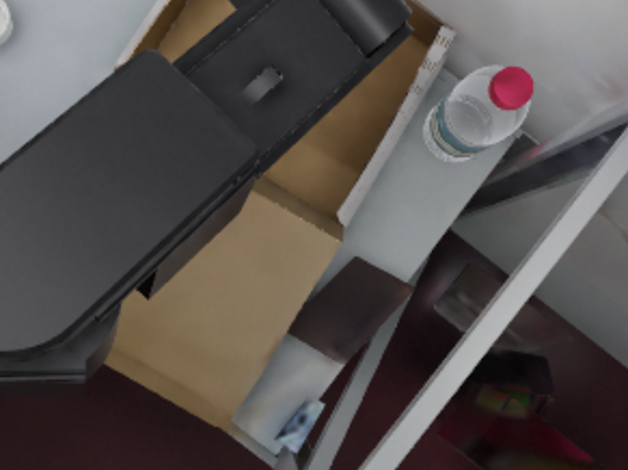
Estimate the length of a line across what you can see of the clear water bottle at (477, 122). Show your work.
Physical size ~ 5.8 cm
Edges: (452, 90), (495, 144)
Size in pixels = sqrt((495 - 452)**2 + (144 - 90)**2) = 69 px
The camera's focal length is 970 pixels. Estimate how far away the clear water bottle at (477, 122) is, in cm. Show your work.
Depth = focal length * physical size / size in pixels = 970 * 5.8 / 69 = 81.5 cm
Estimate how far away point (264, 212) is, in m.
0.876
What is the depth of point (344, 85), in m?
0.564
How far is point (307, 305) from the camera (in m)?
0.933
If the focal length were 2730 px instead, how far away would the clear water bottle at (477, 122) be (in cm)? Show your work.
Depth = focal length * physical size / size in pixels = 2730 * 5.8 / 69 = 229.5 cm
